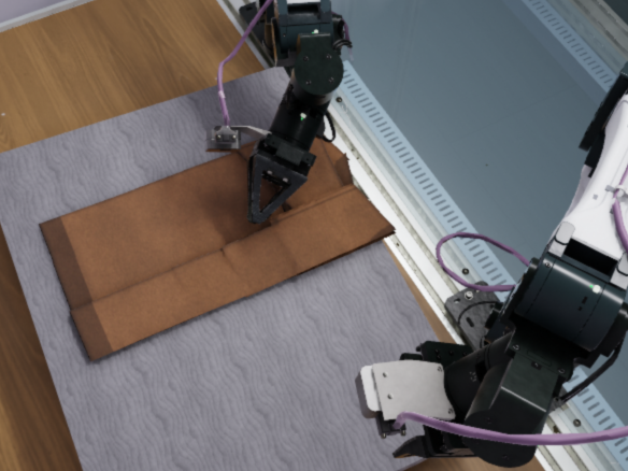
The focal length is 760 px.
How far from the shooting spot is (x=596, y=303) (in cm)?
55.0

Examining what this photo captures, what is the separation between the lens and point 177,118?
108.2 centimetres

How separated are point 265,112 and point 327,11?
0.20 meters

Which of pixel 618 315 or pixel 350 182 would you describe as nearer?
pixel 618 315

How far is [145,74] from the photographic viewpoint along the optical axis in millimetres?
1229

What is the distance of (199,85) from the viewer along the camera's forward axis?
4.009ft

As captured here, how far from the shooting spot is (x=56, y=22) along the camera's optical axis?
1.28 meters

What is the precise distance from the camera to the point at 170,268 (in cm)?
95.6

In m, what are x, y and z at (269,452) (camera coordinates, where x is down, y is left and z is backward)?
(0.247, 0.051, -0.846)

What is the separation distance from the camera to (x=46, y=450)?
0.92 metres

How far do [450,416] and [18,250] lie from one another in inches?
23.75

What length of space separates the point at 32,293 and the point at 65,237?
83mm

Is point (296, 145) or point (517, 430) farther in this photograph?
point (296, 145)

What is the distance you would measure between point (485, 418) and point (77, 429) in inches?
19.94

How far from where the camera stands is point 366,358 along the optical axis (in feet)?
2.98

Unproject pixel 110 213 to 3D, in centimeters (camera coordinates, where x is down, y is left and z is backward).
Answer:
(-2.7, 26.3, -99.5)

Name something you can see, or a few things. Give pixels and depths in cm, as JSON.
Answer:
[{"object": "board", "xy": [200, 445], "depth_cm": 84.7}]

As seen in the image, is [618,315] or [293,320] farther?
[293,320]
